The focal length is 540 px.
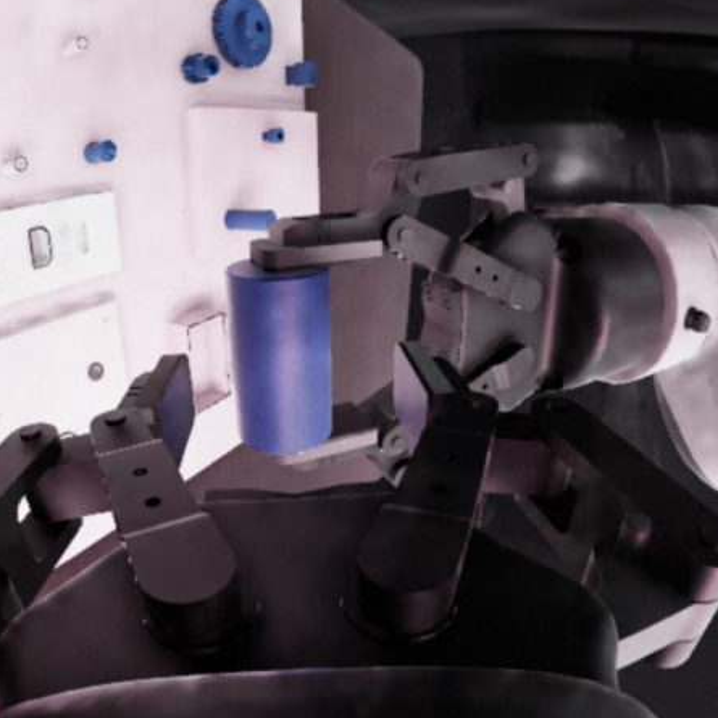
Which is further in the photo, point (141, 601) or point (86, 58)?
point (86, 58)

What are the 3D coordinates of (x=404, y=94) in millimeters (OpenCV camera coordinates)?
(63, -336, 628)

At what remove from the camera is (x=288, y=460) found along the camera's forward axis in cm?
17.7

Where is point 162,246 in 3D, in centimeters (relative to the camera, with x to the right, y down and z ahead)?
(-12.8, -7.4, 32.9)

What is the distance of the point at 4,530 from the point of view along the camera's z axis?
0.078 m

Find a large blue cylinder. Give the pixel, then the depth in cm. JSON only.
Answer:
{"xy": [294, 318], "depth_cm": 15.2}

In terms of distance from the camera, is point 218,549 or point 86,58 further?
point 86,58

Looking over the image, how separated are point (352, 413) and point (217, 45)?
0.291 meters

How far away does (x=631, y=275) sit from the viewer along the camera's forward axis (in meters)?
0.199

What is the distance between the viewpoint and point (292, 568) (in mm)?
70

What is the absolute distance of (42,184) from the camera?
240 mm

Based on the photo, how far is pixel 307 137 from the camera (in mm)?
427

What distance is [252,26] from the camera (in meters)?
0.328

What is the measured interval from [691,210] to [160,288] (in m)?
0.334

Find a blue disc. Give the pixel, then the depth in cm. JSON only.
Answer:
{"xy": [233, 18], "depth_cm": 32.2}

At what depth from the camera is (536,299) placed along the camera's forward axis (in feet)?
0.634

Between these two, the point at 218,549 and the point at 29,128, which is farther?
the point at 29,128

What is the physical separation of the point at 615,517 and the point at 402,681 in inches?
2.78
